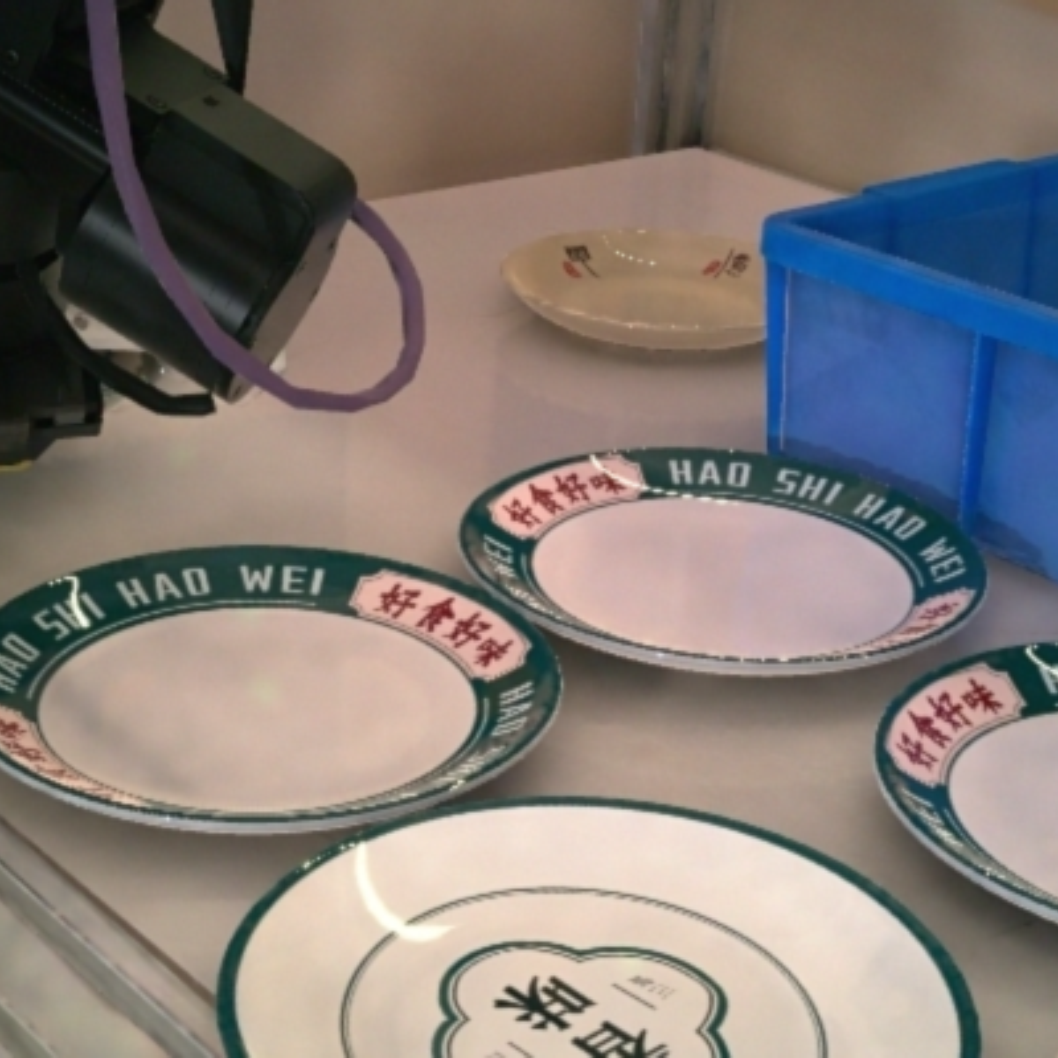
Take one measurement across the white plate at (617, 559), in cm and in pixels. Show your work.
Actual size ≈ 18.1 cm
Edge pixels: (457, 539), (989, 583)
Size in the image = √((989 - 457)² + (583 - 539)²) = 534 px
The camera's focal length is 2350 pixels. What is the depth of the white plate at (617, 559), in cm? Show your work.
Depth = focal length · actual size / size in the image = 2350 · 18.1 / 534 = 79.7 cm
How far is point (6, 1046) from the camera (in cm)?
57.7
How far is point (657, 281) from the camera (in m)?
1.135
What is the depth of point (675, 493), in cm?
87.5
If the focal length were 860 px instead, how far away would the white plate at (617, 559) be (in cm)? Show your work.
Depth = focal length · actual size / size in the image = 860 · 18.1 / 534 = 29.1 cm
